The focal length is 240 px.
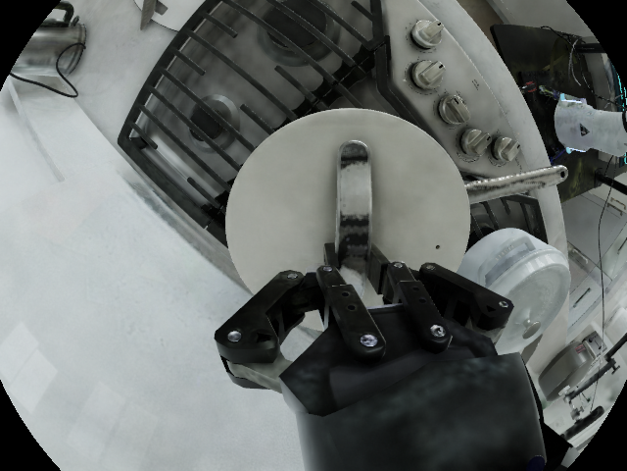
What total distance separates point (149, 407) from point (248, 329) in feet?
0.778

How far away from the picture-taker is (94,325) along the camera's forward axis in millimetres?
177

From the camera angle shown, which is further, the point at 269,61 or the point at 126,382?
the point at 269,61

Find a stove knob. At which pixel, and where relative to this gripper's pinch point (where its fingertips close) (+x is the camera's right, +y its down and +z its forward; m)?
[454, 104], offset (0.162, -0.188, 0.073)

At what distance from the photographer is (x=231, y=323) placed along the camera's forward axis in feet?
0.275

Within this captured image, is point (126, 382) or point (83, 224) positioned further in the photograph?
point (83, 224)

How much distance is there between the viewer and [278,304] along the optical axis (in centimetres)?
10.1

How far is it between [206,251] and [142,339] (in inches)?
8.28

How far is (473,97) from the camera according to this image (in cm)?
26.9

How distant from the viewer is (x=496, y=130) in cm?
28.7

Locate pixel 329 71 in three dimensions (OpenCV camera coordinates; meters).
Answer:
(0.025, -0.249, 0.301)

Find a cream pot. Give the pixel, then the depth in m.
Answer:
(479, 194), 0.201 m

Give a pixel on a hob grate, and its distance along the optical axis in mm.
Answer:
(127, 144), 300 mm

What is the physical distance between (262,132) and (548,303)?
22.50 inches

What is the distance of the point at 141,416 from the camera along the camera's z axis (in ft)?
0.504

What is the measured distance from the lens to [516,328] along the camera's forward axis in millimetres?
280

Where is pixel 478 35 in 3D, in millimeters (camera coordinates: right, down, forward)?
(271, -327, 222)

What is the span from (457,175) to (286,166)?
12.2cm

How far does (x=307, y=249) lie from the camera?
18.3 cm

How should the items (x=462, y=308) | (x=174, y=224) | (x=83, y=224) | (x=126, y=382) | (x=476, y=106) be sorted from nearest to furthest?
(x=462, y=308) < (x=126, y=382) < (x=83, y=224) < (x=476, y=106) < (x=174, y=224)
